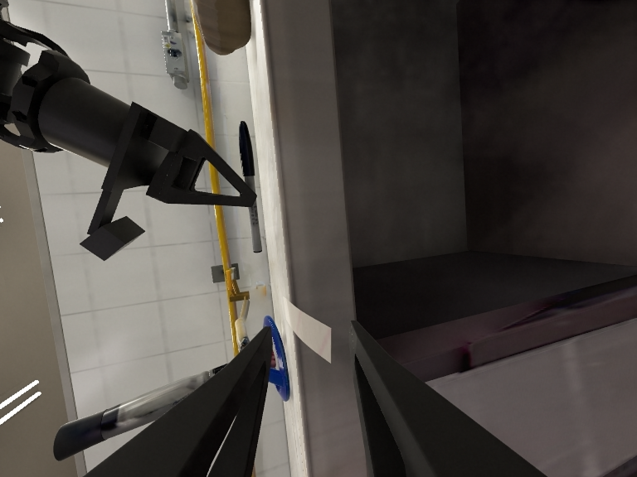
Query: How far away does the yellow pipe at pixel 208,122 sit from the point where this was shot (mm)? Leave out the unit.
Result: 602
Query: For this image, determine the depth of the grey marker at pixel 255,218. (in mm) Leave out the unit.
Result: 239
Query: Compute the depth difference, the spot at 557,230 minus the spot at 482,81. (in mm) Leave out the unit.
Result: -154
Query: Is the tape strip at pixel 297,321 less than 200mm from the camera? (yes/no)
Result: yes
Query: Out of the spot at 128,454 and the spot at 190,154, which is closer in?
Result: spot at 128,454
